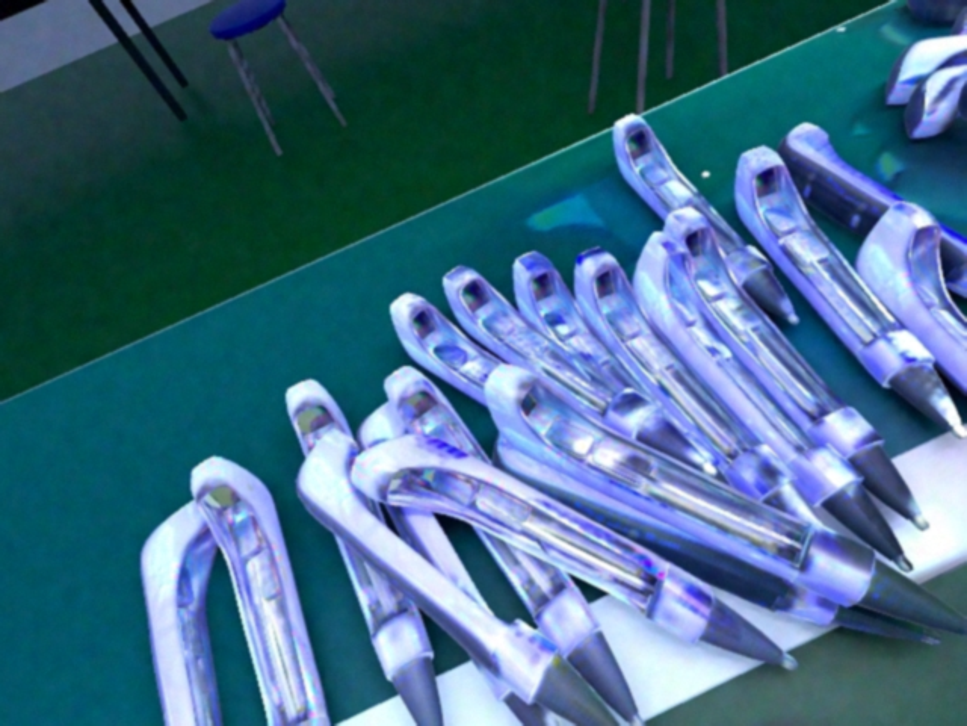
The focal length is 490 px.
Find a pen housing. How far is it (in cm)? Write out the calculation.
Pixel: (732, 513)
Edge pixels: (708, 542), (735, 489)
Span in pixels = √((735 − 708)² + (542 − 489)²) = 59 px
Actual span ≈ 2.3 cm
Distance from the camera = focal length × actual span / span in pixels = 490 × 2.3 / 59 = 19.1 cm
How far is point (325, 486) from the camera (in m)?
0.23
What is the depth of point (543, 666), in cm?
17.1
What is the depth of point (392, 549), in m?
0.20
